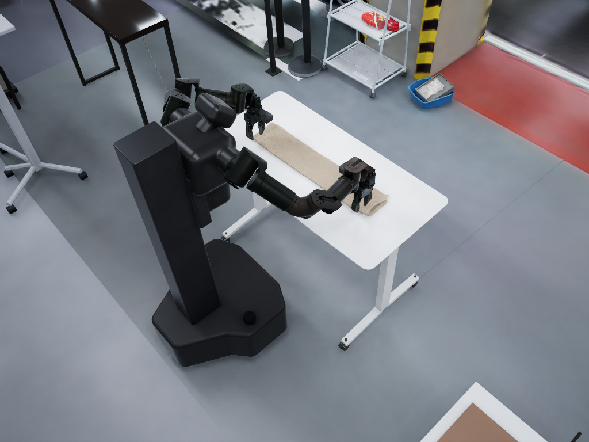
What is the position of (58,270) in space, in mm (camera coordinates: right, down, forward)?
(-1437, 299, 3444)

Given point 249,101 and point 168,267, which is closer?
point 168,267

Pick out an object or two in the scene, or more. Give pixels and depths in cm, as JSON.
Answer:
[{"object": "grey tray", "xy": [441, 79], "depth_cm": 428.8}, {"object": "rack", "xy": [360, 64], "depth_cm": 454.6}, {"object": "long brown towel", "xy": [325, 178], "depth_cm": 275.4}, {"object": "blue bin", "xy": [441, 102], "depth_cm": 425.7}, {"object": "snack bag", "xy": [376, 21], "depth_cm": 415.6}, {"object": "post", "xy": [297, 67], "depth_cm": 464.0}]

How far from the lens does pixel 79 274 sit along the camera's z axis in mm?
3419

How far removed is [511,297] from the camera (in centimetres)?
320.1

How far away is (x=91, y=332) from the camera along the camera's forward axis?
315.6 cm

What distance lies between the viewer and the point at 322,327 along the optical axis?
312.3cm

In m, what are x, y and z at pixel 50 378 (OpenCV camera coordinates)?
(-1.286, 0.834, 2.987)

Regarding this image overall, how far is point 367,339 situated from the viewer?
10.065 feet

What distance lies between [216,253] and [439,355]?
130.8 cm

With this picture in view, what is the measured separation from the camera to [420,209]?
2616 mm

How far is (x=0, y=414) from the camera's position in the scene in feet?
9.423

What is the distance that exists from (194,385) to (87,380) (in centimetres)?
57.4

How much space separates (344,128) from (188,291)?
206.3 centimetres

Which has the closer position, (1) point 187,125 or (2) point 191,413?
(1) point 187,125

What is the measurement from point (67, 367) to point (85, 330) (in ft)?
0.748

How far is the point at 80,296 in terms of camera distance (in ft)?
10.881

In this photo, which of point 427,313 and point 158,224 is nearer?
point 158,224
